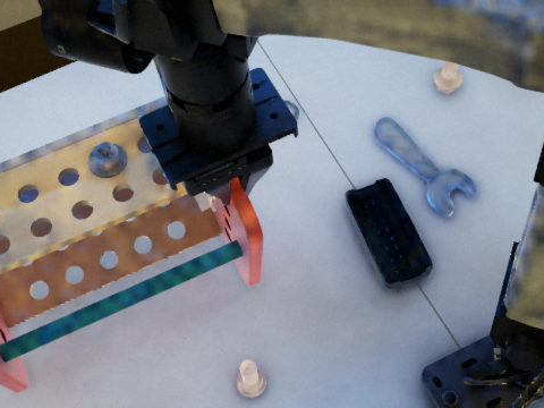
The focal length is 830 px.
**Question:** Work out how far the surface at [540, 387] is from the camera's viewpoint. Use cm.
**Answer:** 62.4 centimetres

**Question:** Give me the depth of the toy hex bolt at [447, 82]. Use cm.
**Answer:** 91.3 centimetres

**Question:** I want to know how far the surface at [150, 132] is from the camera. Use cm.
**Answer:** 59.6 centimetres

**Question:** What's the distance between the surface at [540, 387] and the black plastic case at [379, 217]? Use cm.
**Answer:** 27.6 centimetres

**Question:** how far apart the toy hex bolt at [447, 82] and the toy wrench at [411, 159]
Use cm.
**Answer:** 10.3 centimetres

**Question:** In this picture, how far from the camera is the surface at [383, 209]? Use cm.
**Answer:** 85.7 centimetres

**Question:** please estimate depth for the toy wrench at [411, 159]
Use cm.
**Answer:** 87.9 centimetres

